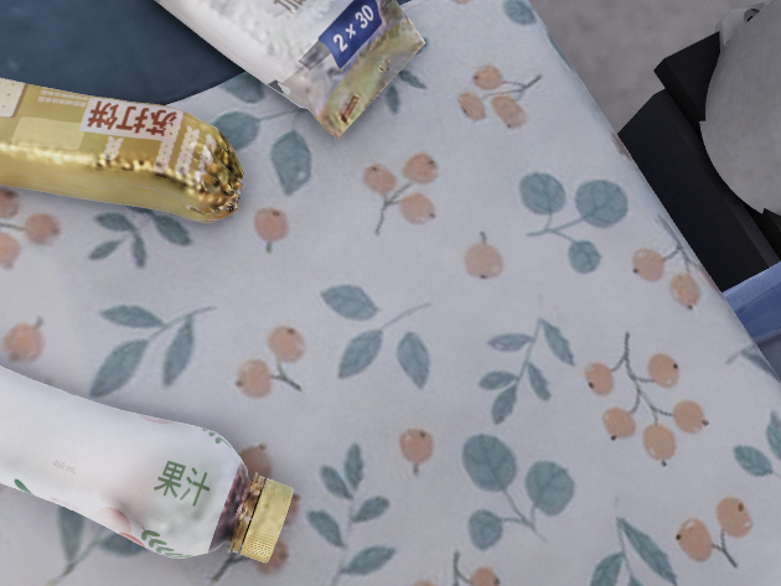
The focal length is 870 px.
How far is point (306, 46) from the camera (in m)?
0.523
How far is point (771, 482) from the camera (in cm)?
54.0
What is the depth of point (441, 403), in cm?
53.4
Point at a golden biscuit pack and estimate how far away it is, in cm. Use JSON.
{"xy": [37, 157], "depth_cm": 48.9}
